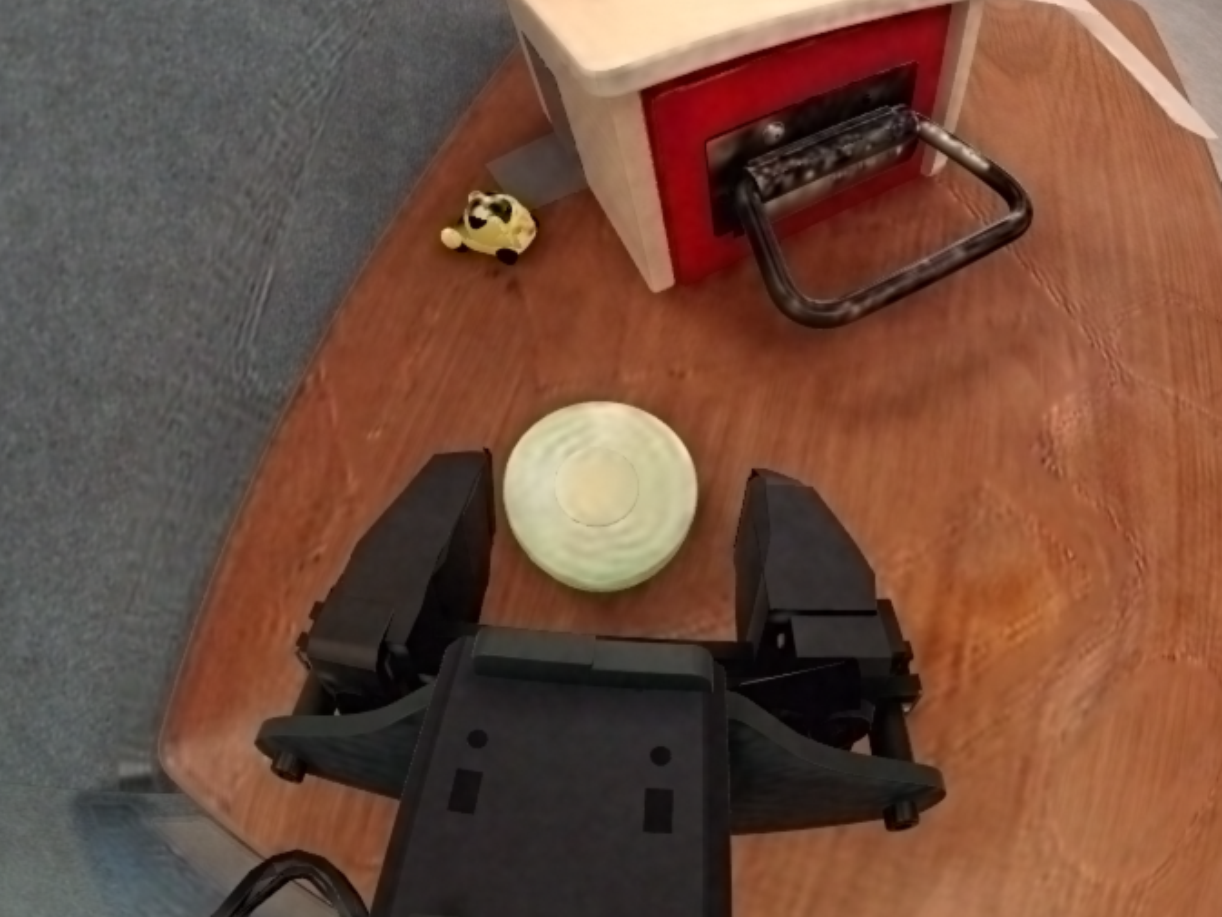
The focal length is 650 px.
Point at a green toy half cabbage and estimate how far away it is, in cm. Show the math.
Pixel: (609, 498)
Endpoints: (502, 496), (697, 496)
Size in the image = 697 - 502 = 195 px
Real size ≈ 5.0 cm
Depth = focal length × real size / size in the image = 650 × 5.0 / 195 = 16.7 cm
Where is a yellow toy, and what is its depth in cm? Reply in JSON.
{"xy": [498, 236], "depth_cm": 23.6}
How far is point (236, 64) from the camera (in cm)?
18.0
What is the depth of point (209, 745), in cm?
18.0
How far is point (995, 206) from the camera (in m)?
0.228
